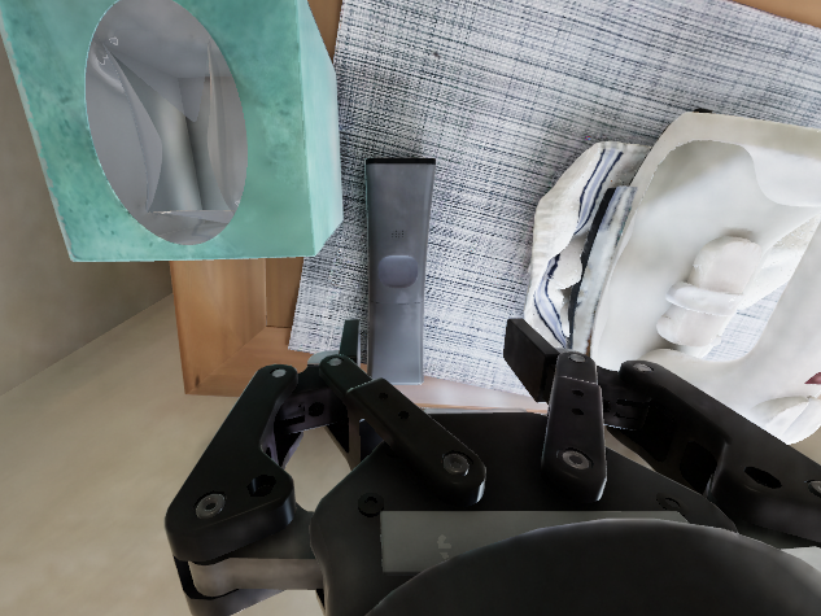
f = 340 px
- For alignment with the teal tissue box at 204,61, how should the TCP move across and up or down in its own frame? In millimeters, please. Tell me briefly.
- It's 97 millimeters to the left and 117 millimeters up.
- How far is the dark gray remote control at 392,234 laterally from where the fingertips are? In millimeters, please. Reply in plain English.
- Roughly 13 millimeters to the left for the dark gray remote control at 392,234.
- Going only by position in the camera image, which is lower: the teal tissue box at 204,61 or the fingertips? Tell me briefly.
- The fingertips are lower in the camera image.
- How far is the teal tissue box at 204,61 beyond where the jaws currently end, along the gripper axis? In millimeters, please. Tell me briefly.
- 7 millimeters more.
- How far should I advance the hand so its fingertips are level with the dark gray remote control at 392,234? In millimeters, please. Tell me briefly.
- The dark gray remote control at 392,234: 105 millimeters.
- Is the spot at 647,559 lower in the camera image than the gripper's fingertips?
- Yes.
